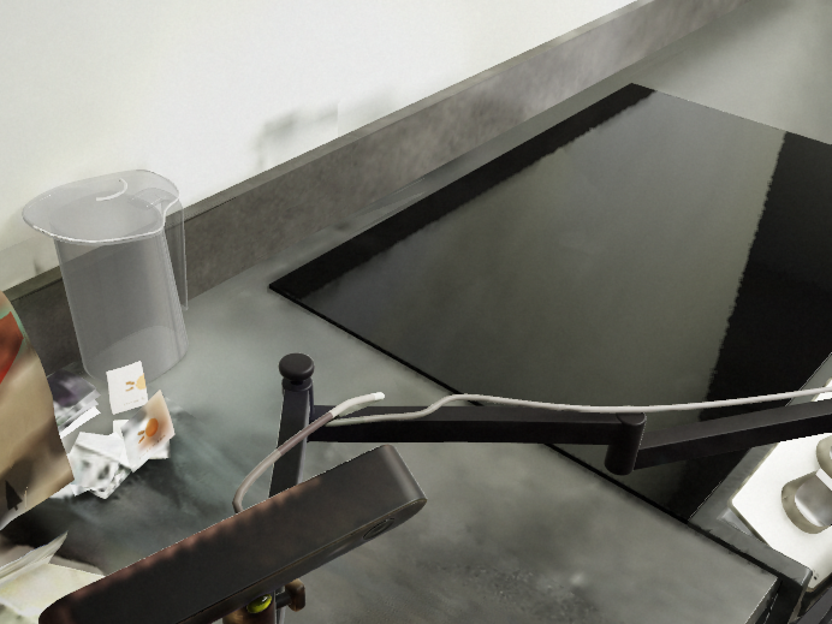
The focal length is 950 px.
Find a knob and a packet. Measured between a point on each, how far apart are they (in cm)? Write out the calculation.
Knob: at (815, 493), depth ≈ 80.7 cm
Packet: at (150, 427), depth ≈ 83.9 cm
Offset in the image plane ≈ 57.2 cm
Depth offset = 83.9 - 80.7 = 3.2 cm
Straight-line distance = √(offset in the image plane² + depth offset²) = √(57.2² + 3.2²) = 57.3 cm
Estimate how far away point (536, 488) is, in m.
0.829
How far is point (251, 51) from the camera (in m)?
0.988
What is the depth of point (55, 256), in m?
0.913
